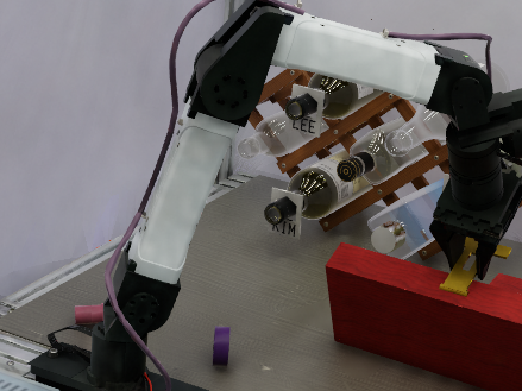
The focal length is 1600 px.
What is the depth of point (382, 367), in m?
1.926
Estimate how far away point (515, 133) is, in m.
1.723
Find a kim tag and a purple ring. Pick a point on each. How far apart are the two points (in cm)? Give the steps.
Kim tag: at (276, 194), depth ~ 220.0 cm
Purple ring: at (219, 359), depth ~ 187.9 cm
Difference in the image plane ~ 20.3 cm
Depth difference = 220.0 - 187.9 = 32.1 cm
Distance = sqrt(difference in the image plane**2 + depth difference**2) = sqrt(20.3**2 + 32.1**2) = 38.0 cm
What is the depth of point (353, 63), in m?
1.682
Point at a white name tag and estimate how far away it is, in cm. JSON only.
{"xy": [315, 124], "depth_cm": 217.7}
